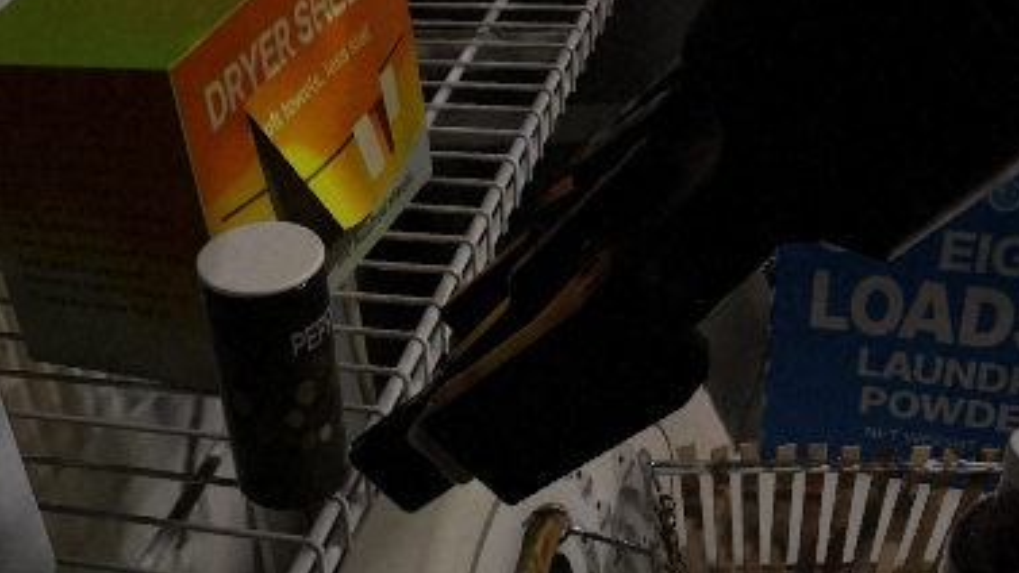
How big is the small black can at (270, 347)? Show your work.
Real span ≈ 9.7 cm
Edges: (254, 221), (292, 510)
Apparent span = √((292 − 254)² + (510 − 221)²) = 291 px
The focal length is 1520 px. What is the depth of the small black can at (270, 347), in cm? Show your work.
Distance from the camera = focal length × real span / apparent span = 1520 × 9.7 / 291 = 50.7 cm
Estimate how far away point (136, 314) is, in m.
0.576
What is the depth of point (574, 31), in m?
0.818
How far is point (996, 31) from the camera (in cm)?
24.4
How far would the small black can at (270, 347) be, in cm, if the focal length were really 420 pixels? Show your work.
Distance from the camera = focal length × real span / apparent span = 420 × 9.7 / 291 = 14.0 cm
